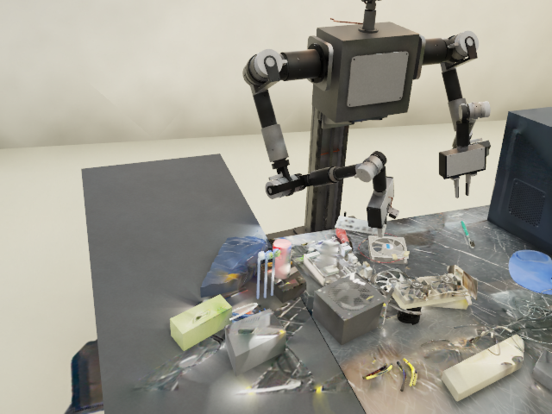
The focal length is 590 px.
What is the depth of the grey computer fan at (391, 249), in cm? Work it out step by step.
Physical size ≈ 12.3 cm
Edge pixels: (369, 248), (407, 250)
Size in the image = √((407 - 369)² + (250 - 248)²) = 38 px
Distance = focal length · physical size / size in the image = 590 · 12.3 / 38 = 191.0 cm
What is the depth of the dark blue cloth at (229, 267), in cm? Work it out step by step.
Physical size ≈ 13.0 cm
Edge pixels: (214, 259), (251, 278)
Size in the image = √((251 - 214)² + (278 - 259)²) = 42 px
Distance = focal length · physical size / size in the image = 590 · 13.0 / 42 = 182.6 cm
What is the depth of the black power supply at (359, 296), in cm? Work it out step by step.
Physical size ≈ 17.2 cm
Edge pixels: (351, 273), (372, 329)
Size in the image = √((372 - 351)² + (329 - 273)²) = 60 px
Distance = focal length · physical size / size in the image = 590 · 17.2 / 60 = 169.1 cm
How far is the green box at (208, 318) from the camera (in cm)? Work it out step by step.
Physical size ≈ 17.6 cm
Edge pixels: (172, 337), (231, 307)
Size in the image = √((231 - 172)² + (337 - 307)²) = 66 px
Distance = focal length · physical size / size in the image = 590 · 17.6 / 66 = 157.3 cm
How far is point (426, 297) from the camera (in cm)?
160.6
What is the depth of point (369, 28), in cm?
196.5
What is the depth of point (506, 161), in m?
2.012
